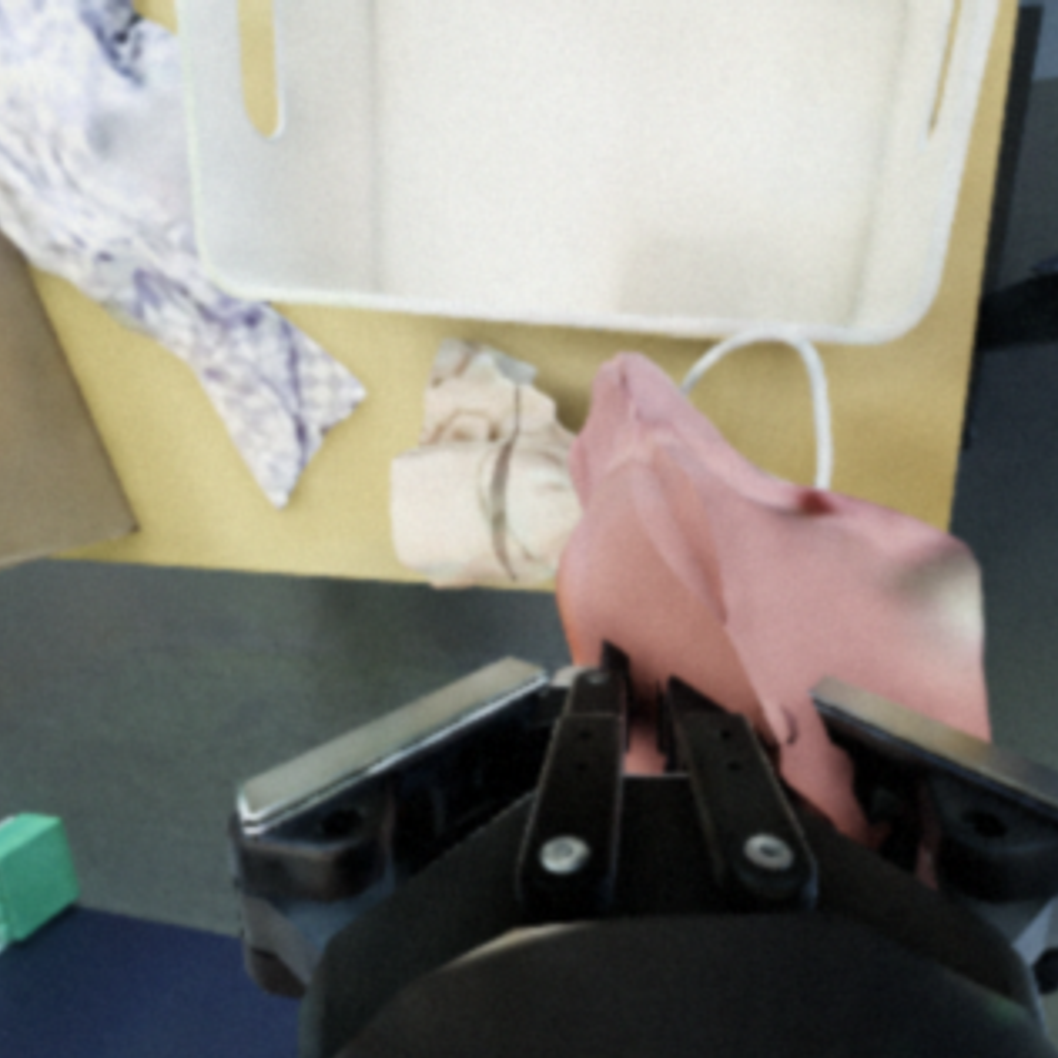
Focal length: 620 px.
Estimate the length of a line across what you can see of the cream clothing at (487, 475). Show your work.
Real size ≈ 18.2 cm
Edges: (487, 345), (487, 581)
Apparent size = 581 − 345 = 236 px
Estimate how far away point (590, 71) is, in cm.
41.7
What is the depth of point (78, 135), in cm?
45.3
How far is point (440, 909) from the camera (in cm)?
7.6
